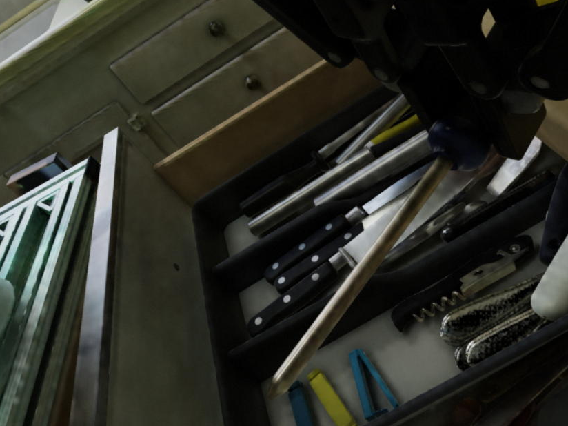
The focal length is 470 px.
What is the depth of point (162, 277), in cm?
43.6
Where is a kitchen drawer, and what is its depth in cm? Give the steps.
Position in the image: (200, 32)
Edge pixels: (177, 20), (205, 63)
Span in the image = sqrt((205 - 177)^2 + (63 - 20)^2) = 51 px
Actual span ≈ 10.1 cm
Depth = focal length * actual span / span in the image = 470 * 10.1 / 51 = 93.1 cm
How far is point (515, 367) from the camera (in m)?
0.325
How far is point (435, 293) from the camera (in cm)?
38.0
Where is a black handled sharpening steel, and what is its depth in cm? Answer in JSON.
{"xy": [279, 191], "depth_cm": 54.8}
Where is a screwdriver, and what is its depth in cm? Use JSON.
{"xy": [469, 151], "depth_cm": 15.9}
